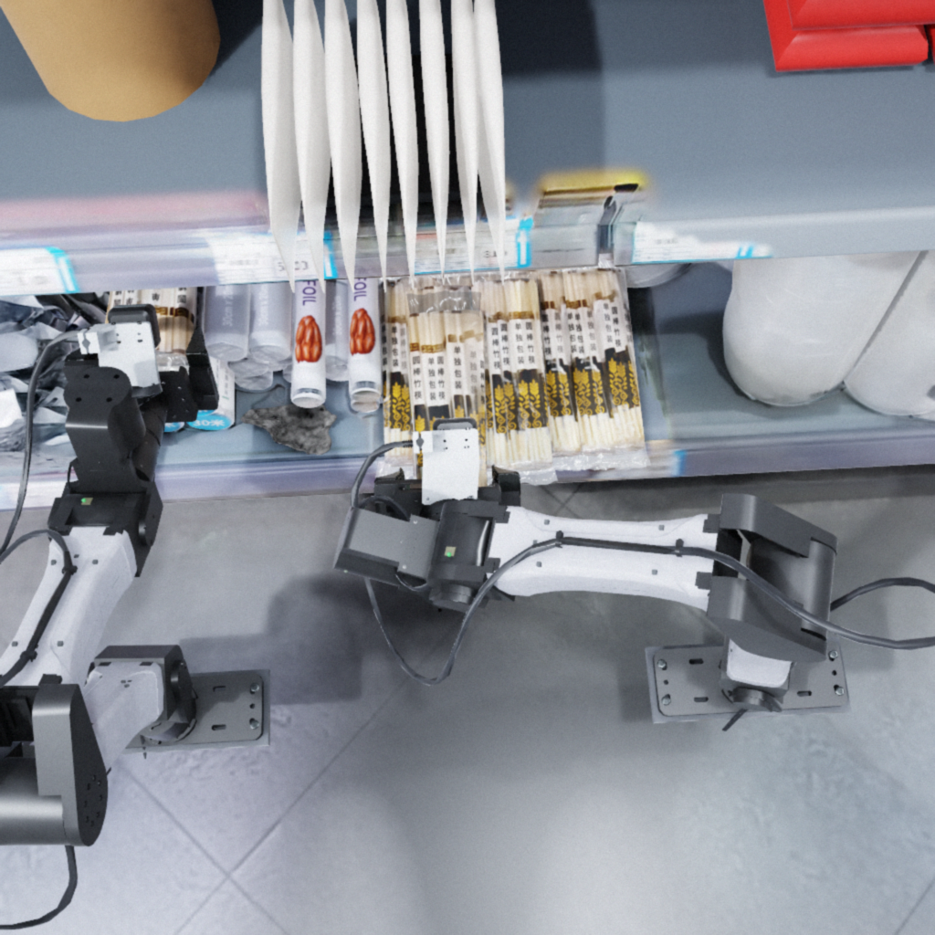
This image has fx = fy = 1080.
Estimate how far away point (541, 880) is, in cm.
125.7
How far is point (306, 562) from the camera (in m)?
1.38
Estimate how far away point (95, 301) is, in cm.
117.0
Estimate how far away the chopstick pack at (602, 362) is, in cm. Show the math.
Actual size ≈ 7.1 cm
Edges: (572, 365), (635, 359)
Apparent size = √((635 - 572)² + (365 - 359)²) = 63 px
Distance = focal length · actual size / apparent size = 1080 · 7.1 / 63 = 121.7 cm
